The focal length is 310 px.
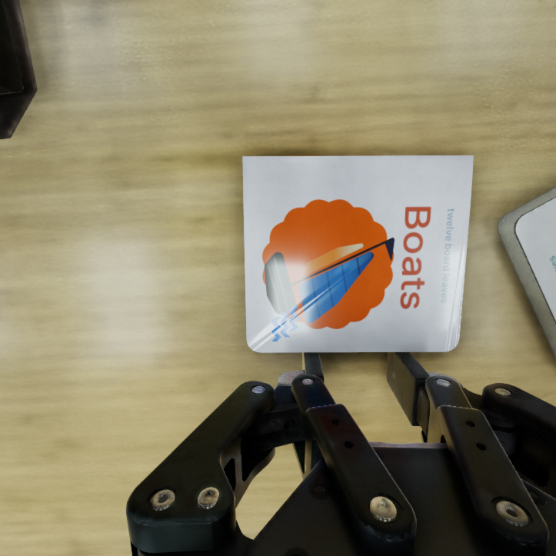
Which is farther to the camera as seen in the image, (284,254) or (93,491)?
(93,491)

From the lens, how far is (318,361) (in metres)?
0.139

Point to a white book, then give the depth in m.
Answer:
[352, 277], 0.141 m

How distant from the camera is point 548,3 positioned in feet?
0.431

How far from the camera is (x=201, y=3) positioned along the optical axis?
0.136 meters

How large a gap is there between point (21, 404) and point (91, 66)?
0.584 feet

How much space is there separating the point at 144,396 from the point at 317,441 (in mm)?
121

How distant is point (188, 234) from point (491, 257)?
0.151 m

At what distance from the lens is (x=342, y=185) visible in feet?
0.441

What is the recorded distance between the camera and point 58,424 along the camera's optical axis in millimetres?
178

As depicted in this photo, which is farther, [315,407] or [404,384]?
[404,384]

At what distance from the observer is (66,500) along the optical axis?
18.7 centimetres

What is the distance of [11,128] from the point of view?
148mm

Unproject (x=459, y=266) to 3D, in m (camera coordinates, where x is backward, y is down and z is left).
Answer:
(-0.139, -0.005, -0.082)

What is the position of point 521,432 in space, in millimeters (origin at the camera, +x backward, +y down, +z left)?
(-111, 55, -88)

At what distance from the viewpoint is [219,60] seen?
0.140 metres

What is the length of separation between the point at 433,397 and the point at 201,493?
80 mm

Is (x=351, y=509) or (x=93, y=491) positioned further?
(x=93, y=491)
